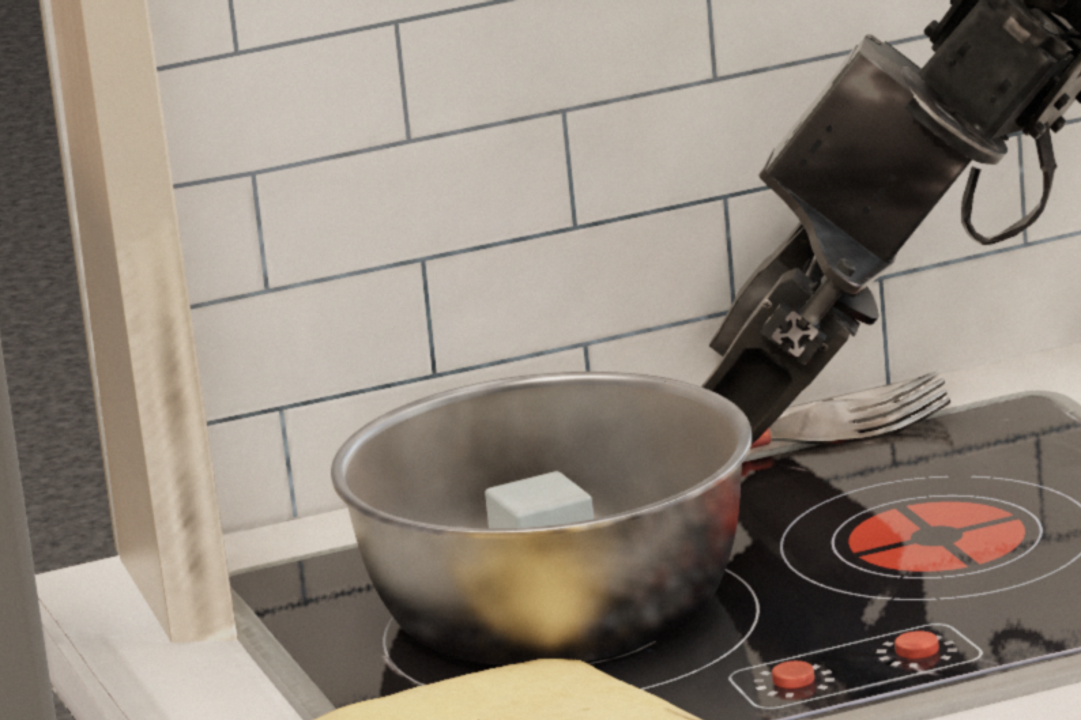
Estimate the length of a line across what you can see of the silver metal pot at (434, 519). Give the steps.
True span ≈ 10.8 cm
Opposite edges: (352, 528), (739, 507)
Span in pixels = √((739 - 352)² + (528 - 507)²) = 388 px
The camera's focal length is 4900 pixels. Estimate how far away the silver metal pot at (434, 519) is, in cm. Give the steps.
Depth = focal length × true span / span in pixels = 4900 × 10.8 / 388 = 136.4 cm
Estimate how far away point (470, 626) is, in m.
1.35
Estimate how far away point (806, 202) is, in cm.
144.7
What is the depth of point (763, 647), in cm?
136.0
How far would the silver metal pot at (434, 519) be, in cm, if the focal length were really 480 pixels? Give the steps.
Depth = focal length × true span / span in pixels = 480 × 10.8 / 388 = 13.4 cm
